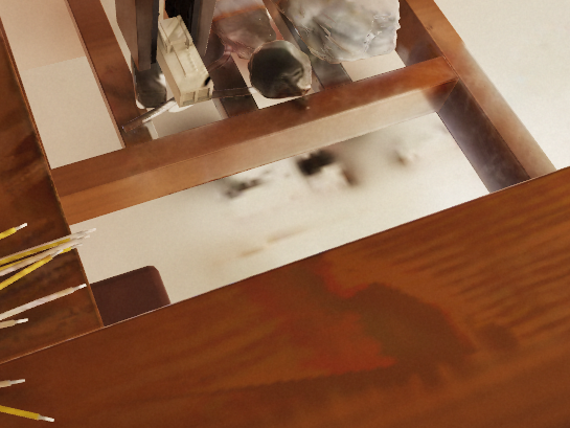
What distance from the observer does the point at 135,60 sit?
21.2cm

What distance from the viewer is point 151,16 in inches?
7.63

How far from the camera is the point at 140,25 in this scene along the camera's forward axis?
0.195 meters

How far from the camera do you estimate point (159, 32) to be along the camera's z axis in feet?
0.674

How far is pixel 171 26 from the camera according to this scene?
0.206 meters

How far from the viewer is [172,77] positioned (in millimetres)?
203

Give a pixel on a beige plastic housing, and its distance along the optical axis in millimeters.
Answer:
(187, 61), 203 millimeters

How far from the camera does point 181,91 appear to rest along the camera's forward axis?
199 millimetres
